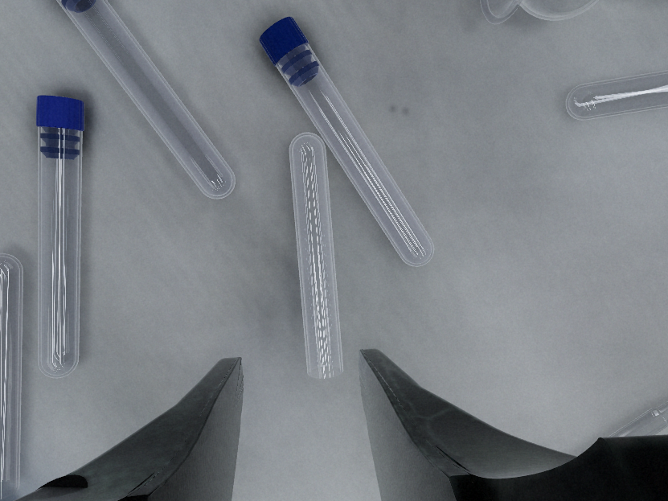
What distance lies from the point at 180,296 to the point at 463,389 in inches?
4.06

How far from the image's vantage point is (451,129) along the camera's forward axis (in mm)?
172

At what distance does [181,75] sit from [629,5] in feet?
0.486

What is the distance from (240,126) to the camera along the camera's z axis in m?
0.168

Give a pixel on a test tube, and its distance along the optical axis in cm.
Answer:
(599, 97), 16.2 cm

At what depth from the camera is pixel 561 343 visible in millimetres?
184

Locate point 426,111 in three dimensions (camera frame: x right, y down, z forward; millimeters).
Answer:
(30, -46, 171)

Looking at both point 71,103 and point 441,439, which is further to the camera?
point 71,103

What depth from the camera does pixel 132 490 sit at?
6.4 cm

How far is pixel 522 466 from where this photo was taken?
6.4 centimetres

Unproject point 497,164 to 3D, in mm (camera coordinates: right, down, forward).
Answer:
(55, -29, 175)

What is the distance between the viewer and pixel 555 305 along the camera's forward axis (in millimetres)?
182

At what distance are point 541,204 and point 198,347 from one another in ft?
0.414

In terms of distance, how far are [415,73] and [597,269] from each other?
93mm

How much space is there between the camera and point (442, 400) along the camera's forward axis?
0.100 metres

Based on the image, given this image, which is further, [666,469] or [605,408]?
[605,408]

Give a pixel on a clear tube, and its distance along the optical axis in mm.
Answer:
(66, 305), 161 mm

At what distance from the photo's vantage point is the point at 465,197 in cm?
17.6

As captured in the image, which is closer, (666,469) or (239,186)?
(666,469)
